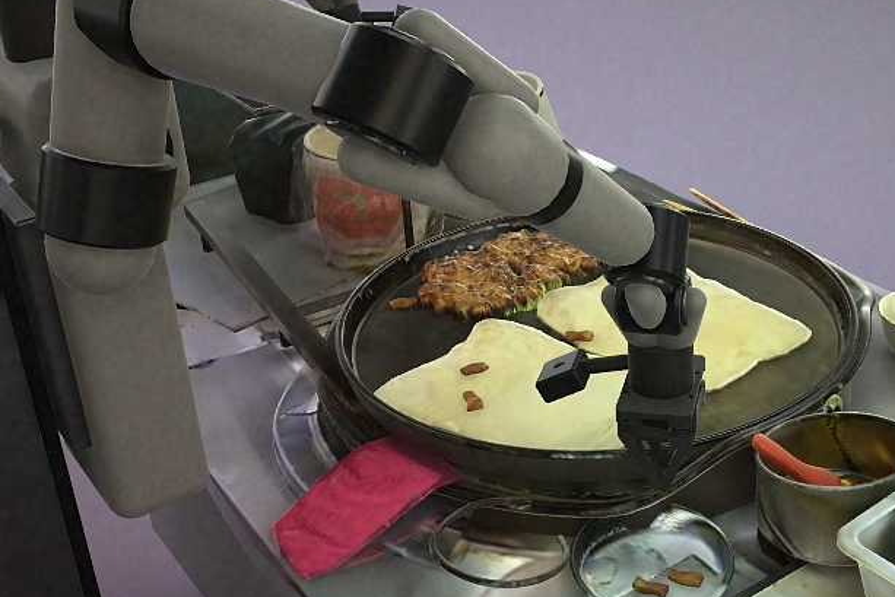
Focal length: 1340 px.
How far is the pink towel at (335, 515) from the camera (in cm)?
128.0
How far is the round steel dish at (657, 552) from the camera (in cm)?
125.6
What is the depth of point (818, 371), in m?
1.431
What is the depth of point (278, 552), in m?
1.300
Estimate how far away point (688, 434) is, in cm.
114.5
